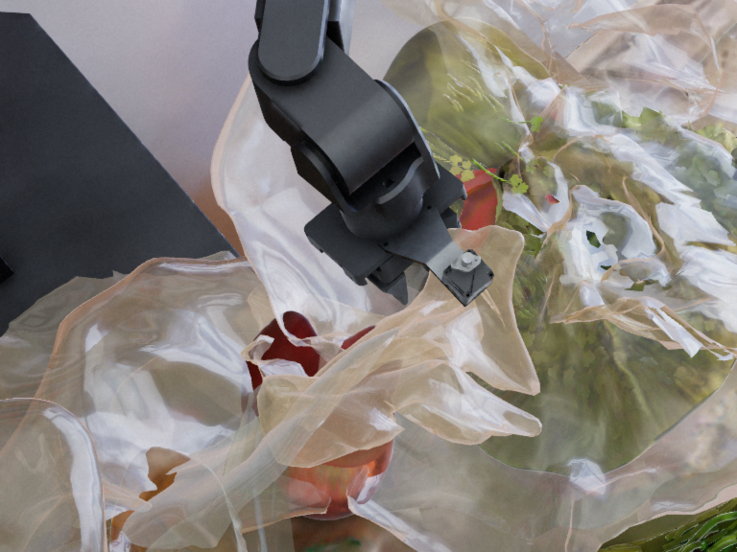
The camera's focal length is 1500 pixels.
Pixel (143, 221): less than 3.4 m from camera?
yes
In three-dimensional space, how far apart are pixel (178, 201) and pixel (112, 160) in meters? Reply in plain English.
Around 0.10 m.
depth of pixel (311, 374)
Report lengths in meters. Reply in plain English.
Depth: 1.18 m.
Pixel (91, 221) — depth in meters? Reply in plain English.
Close to 1.90 m.
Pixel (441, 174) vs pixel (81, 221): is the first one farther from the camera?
no
